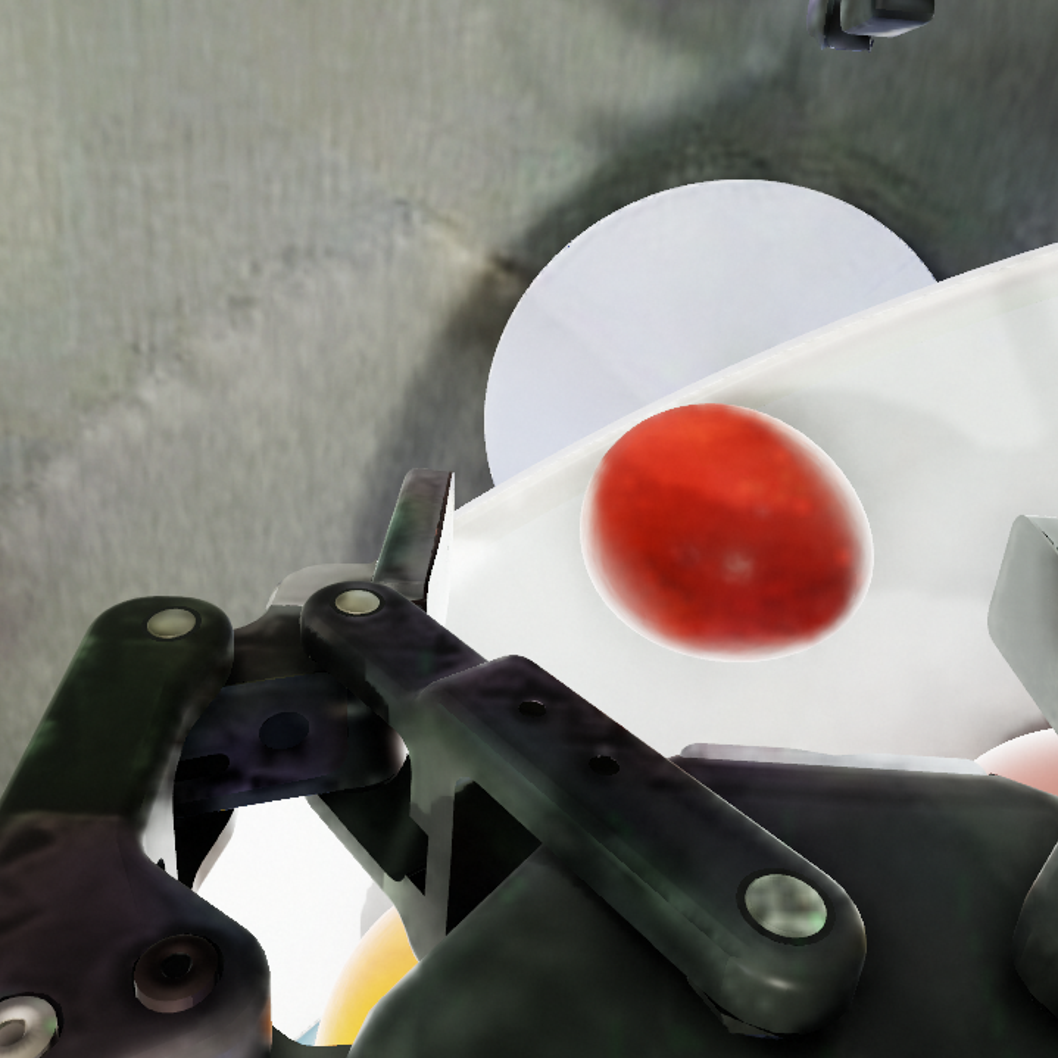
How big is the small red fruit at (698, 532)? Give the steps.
Real size ~ 4.6 cm
Endpoints: (580, 532), (871, 532)
Size in pixels = 871 - 580 = 291 px
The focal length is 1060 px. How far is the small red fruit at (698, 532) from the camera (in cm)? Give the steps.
Distance from the camera = focal length * real size / size in pixels = 1060 * 4.6 / 291 = 16.8 cm
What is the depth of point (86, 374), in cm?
129.6
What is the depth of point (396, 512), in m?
0.141
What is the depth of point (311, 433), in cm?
133.1
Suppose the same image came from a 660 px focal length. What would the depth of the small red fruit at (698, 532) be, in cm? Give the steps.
Distance from the camera = focal length * real size / size in pixels = 660 * 4.6 / 291 = 10.4 cm
